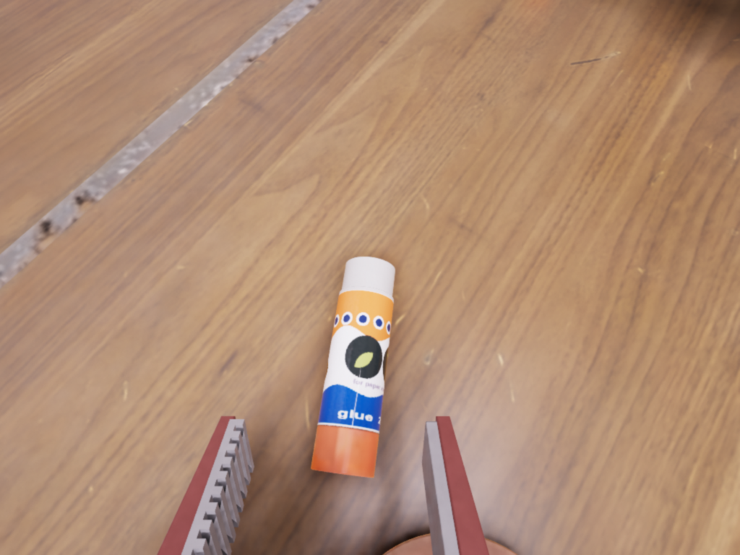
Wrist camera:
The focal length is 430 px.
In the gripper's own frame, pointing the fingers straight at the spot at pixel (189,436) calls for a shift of 2.9 inches to the left and 2.4 inches down.
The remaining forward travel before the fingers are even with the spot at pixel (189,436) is 2.0 inches.
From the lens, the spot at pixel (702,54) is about 11.7 inches away.
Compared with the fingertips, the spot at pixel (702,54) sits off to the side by 9.4 inches to the right.
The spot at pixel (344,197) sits 6.2 inches from the gripper's fingertips.
